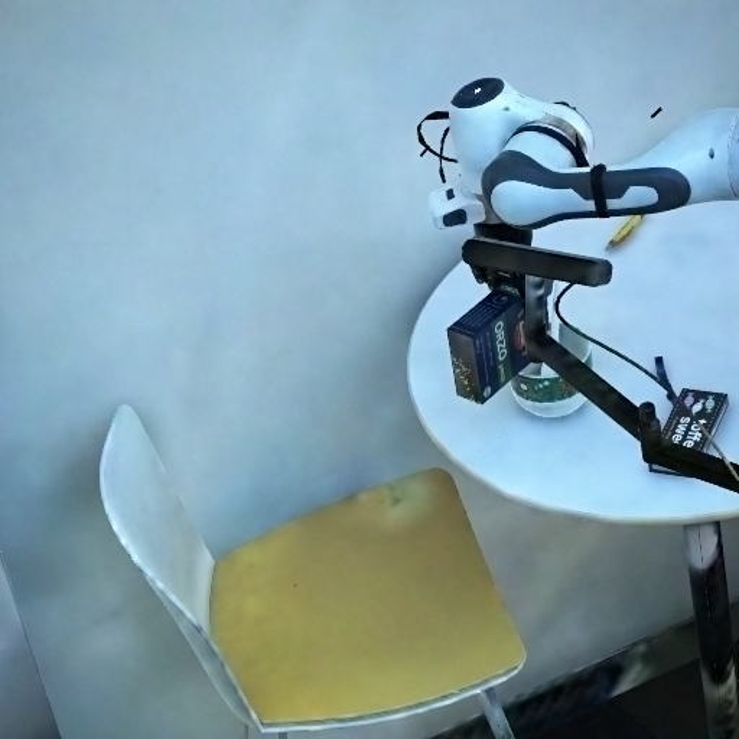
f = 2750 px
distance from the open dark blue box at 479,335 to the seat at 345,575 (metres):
0.6
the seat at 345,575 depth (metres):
4.0
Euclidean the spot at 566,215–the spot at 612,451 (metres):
0.5
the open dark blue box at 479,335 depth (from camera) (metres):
3.5
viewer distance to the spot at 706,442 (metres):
3.7
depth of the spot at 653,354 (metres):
3.9
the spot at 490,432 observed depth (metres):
3.8
